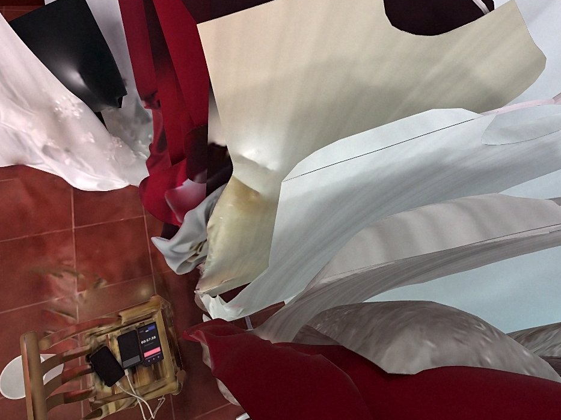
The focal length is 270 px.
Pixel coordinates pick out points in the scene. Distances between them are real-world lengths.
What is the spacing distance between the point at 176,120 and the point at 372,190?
485mm

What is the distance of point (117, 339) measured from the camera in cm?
116.0

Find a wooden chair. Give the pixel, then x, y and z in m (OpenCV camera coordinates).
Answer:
(143,377), at (-0.574, 0.699, 1.160)

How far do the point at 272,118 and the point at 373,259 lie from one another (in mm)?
217

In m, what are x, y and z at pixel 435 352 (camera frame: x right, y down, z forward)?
(0.092, 0.085, 0.166)

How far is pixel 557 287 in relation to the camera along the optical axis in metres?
0.425

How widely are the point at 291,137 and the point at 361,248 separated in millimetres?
220

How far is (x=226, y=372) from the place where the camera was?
0.674ft

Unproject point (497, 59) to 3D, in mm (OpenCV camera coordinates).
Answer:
(225, -157, 282)

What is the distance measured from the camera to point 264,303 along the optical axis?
0.714m

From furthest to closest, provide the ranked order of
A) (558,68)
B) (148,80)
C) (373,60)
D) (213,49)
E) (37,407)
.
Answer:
(37,407) > (148,80) > (558,68) > (373,60) > (213,49)

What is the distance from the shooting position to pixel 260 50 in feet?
0.753

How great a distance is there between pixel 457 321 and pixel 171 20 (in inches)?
17.52

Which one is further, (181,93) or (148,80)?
(148,80)

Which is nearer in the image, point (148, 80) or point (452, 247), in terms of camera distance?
point (452, 247)

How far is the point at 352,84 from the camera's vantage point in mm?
285

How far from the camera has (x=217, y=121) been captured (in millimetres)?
380

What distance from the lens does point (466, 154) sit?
0.211 m

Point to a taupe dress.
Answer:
[482,345]
